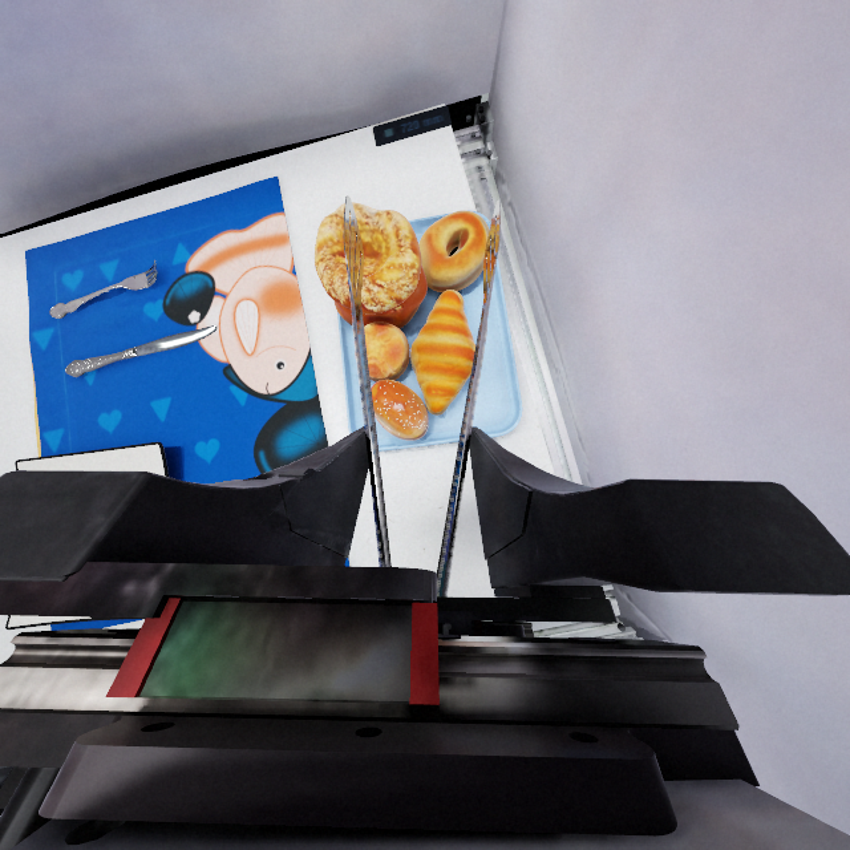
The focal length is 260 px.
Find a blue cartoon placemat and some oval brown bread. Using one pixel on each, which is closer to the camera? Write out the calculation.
Blue cartoon placemat: at (259, 367), depth ≈ 36.0 cm
Oval brown bread: at (393, 396), depth ≈ 29.6 cm
Depths: 29.6 < 36.0
Closer: oval brown bread
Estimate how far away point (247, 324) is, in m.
0.367
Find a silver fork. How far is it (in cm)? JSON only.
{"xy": [142, 283], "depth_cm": 38.3}
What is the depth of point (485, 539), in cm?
11.5
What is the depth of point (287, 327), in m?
0.363
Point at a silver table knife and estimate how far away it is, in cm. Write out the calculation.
Position in the image: (79, 365)
Edges: (65, 371), (217, 327)
Apparent size = √((217 − 65)² + (371 − 327)²) = 158 px
Actual size ≈ 23.5 cm
Distance from the camera = focal length × actual size ÷ apparent size = 260 × 23.5 ÷ 158 = 38.7 cm
